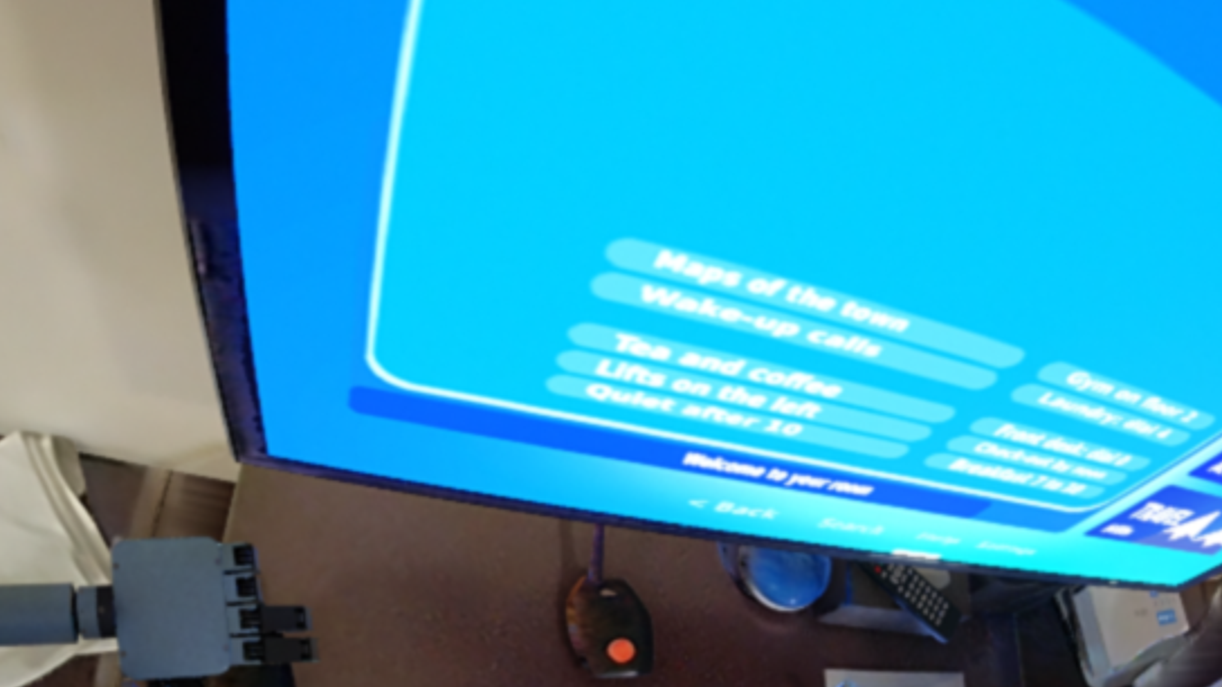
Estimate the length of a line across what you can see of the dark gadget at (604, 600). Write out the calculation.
Real size ≈ 7.7 cm
Edge pixels: (566, 600), (641, 600)
Size in pixels = 641 − 566 = 75 px
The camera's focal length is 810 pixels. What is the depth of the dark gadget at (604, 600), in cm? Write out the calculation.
Depth = focal length × real size ÷ size in pixels = 810 × 7.7 ÷ 75 = 83.2 cm
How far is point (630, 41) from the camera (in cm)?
24.8
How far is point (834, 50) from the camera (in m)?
0.245
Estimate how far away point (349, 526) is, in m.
0.796
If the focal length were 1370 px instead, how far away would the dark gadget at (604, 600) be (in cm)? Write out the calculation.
Depth = focal length × real size ÷ size in pixels = 1370 × 7.7 ÷ 75 = 140.7 cm
